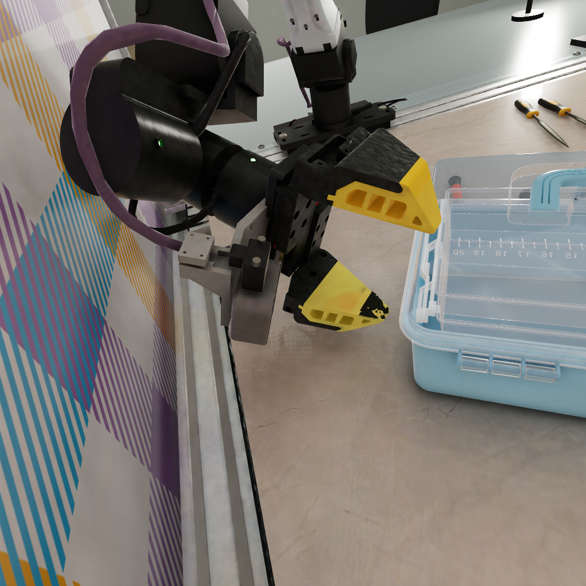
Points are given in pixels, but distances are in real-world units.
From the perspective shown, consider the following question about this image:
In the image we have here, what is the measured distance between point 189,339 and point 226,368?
0.230 ft

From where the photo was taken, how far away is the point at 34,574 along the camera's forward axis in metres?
0.160

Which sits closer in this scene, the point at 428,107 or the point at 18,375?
the point at 18,375

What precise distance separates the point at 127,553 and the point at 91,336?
139 millimetres

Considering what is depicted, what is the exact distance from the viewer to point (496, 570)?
8.13 inches

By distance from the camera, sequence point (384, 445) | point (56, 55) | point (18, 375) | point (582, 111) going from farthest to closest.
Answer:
point (582, 111) → point (56, 55) → point (384, 445) → point (18, 375)

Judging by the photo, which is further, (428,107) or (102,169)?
(428,107)

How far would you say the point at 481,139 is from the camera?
555 mm

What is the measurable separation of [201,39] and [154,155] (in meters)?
0.064

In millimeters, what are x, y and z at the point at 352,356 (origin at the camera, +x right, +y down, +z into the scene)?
(50, 53, 324)

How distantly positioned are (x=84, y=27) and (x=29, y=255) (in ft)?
1.603

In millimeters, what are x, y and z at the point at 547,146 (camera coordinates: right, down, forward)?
(333, -192, 509)

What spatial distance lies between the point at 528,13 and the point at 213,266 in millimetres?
1171

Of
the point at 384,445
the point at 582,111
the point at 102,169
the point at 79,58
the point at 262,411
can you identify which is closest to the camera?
the point at 79,58

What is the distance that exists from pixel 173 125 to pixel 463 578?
301 mm

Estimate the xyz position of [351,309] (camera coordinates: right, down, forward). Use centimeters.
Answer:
(4.4, 1.3, 29.2)

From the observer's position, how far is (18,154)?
0.255 m

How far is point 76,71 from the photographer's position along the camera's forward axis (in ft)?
0.513

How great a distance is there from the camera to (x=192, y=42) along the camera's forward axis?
17.4cm

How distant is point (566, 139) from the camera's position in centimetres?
51.1

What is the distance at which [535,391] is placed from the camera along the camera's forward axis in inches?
9.72

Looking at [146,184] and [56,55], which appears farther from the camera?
[56,55]

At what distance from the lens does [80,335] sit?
0.259 m
